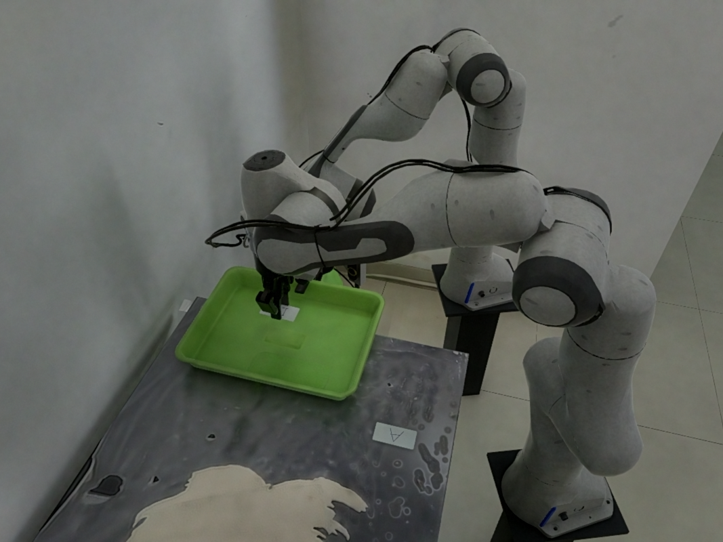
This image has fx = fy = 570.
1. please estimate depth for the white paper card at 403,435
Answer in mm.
about 1021 mm
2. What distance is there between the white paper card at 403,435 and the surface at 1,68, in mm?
about 816 mm
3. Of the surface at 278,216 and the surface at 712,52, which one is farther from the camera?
the surface at 712,52
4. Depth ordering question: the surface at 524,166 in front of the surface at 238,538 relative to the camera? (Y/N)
N
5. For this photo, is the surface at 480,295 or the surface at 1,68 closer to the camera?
the surface at 1,68
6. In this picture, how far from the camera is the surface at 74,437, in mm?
about 1005 mm
